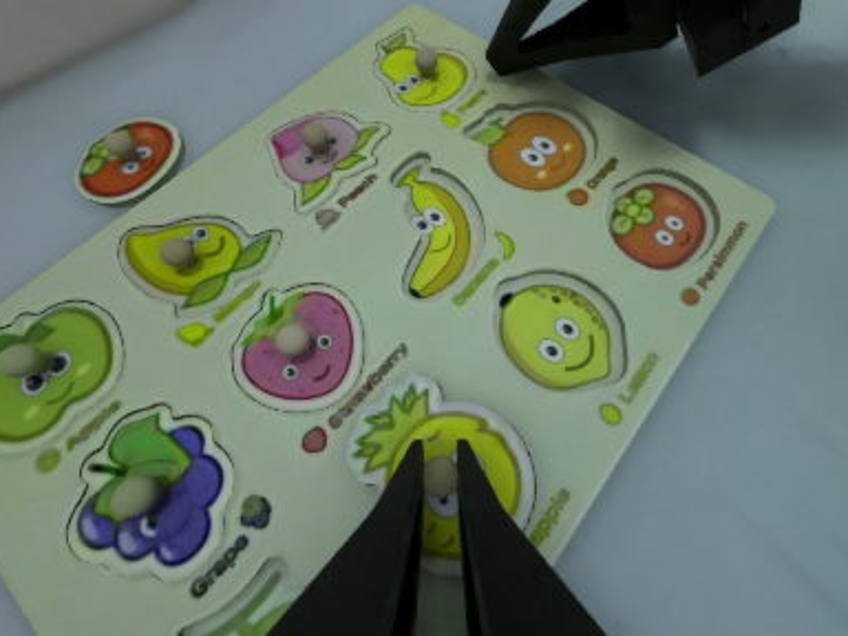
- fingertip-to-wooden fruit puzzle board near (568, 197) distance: 0.122 meters
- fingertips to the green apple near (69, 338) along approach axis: 0.039 meters
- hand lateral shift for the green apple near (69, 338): 0.146 meters left
